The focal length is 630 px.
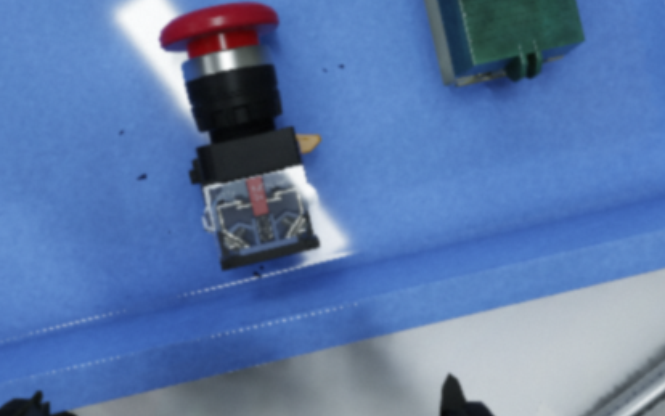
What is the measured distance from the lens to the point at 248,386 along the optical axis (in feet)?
0.738

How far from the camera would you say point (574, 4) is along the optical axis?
7.88 inches

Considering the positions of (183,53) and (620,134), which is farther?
(620,134)

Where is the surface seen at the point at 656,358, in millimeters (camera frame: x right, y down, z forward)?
(121, 56, 247)

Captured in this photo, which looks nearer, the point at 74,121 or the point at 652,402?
the point at 74,121

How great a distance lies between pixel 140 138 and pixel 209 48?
4.6 centimetres

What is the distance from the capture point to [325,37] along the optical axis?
0.219m

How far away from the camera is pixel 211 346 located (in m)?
0.190

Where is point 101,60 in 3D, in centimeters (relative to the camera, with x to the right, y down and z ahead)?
(-7.8, -5.0, 20.8)

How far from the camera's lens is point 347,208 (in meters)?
0.223

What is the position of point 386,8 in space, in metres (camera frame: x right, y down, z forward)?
(0.019, -0.071, 0.221)

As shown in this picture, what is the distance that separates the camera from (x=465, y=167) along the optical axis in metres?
0.229

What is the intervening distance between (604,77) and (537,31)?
2.02 inches

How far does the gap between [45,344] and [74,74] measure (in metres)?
0.089

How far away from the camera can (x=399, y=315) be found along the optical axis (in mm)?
198

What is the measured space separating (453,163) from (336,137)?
4.3 cm

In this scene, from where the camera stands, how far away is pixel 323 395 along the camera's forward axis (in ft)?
0.752

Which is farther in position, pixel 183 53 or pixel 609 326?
pixel 609 326

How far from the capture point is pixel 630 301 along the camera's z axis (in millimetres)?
244

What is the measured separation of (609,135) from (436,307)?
3.86 inches
